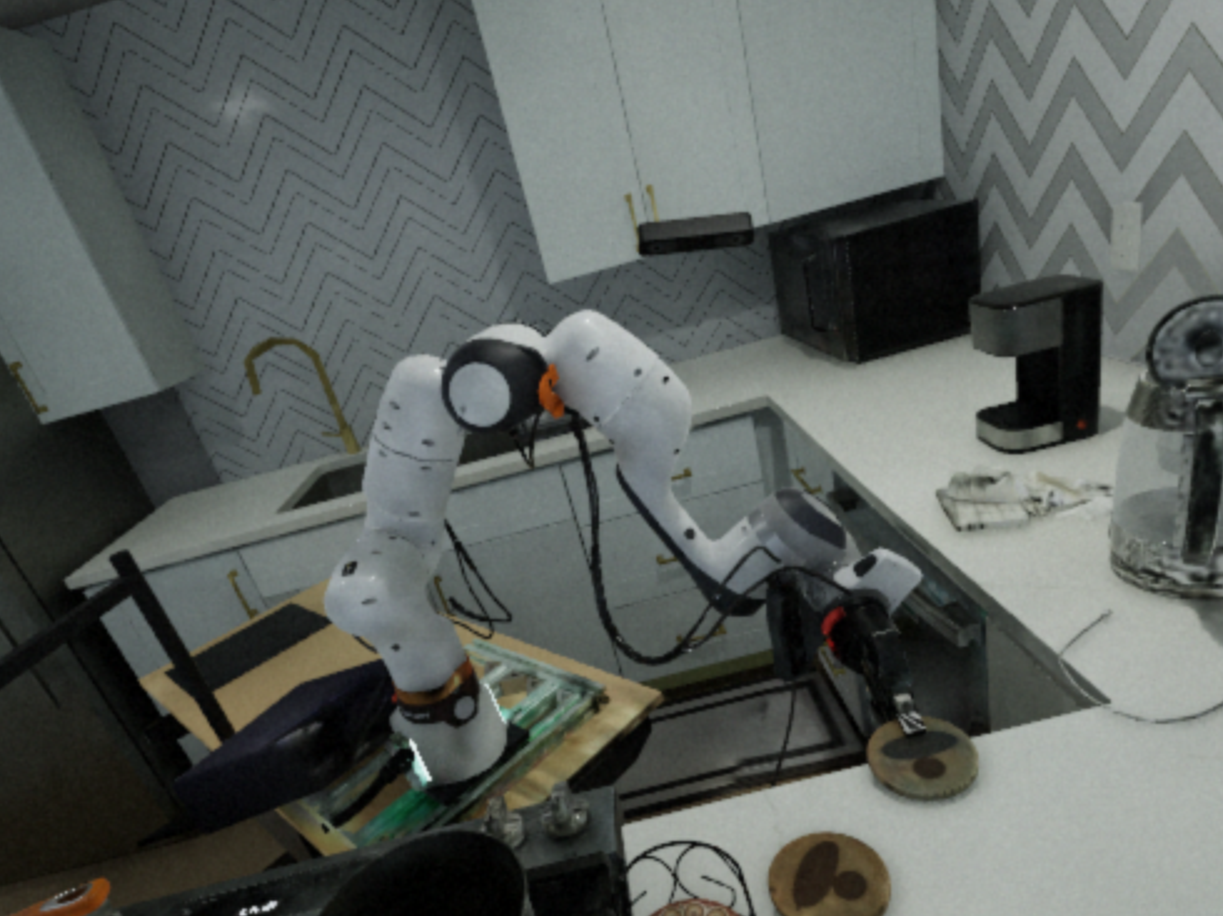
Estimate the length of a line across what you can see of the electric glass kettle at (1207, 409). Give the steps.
Actual size ≈ 30.4 cm
Endpoints: (1188, 583), (1220, 294)
Size in the image = √((1220 − 1188)² + (583 − 294)²) = 291 px
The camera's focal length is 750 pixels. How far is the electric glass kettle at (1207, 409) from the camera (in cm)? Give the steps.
Depth = focal length × actual size / size in the image = 750 × 30.4 / 291 = 78.4 cm
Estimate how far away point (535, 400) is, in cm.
82.4
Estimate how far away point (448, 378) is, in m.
0.805
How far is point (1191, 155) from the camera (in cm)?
125.0
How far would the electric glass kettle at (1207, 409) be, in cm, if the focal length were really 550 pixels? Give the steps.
Depth = focal length × actual size / size in the image = 550 × 30.4 / 291 = 57.5 cm
